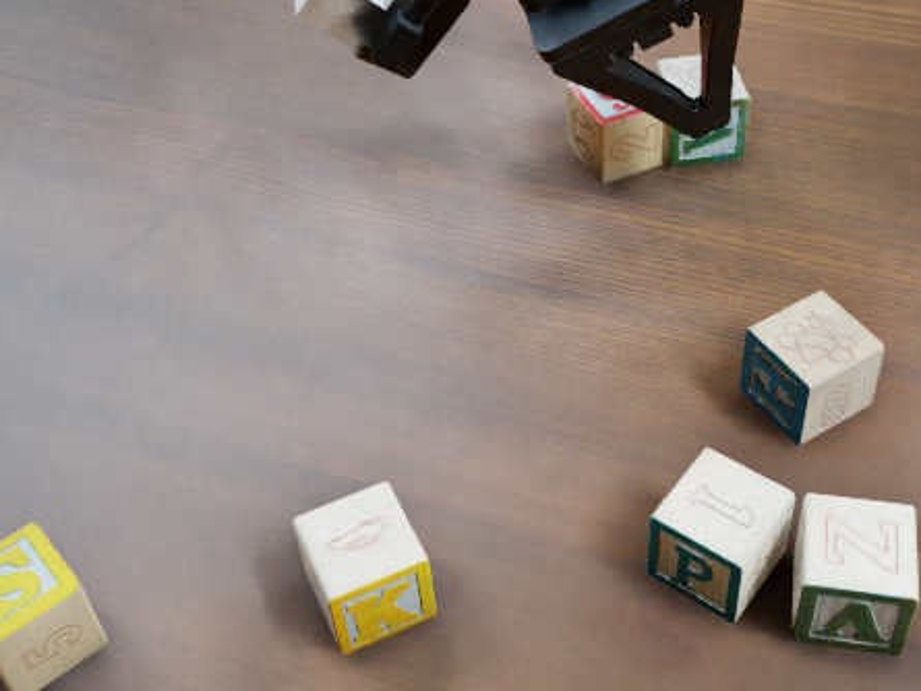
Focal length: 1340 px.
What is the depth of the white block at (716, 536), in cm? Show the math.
Real size ≈ 4.1 cm
Edge pixels: (682, 593), (755, 472)
Size in the image = √((755 − 682)² + (593 − 472)²) = 141 px
Distance from the camera = focal length × real size / size in the image = 1340 × 4.1 / 141 = 39.0 cm
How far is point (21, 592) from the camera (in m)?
0.367
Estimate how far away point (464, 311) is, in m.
0.472
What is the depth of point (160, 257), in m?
0.502
